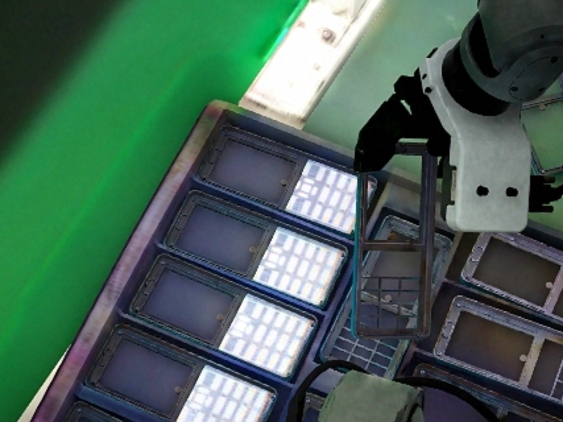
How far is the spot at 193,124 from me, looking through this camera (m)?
It's 1.32 m away.

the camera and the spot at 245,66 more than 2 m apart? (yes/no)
No.

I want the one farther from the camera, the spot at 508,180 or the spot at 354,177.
It would be the spot at 354,177.

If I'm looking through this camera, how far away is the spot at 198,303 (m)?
About 1.24 m.

